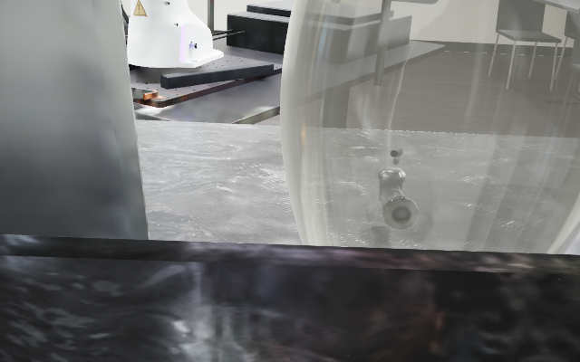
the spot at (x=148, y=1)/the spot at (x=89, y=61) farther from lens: the spot at (x=148, y=1)
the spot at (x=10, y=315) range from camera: 420 mm
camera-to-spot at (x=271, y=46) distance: 1747 mm
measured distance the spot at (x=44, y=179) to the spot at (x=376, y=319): 249 mm
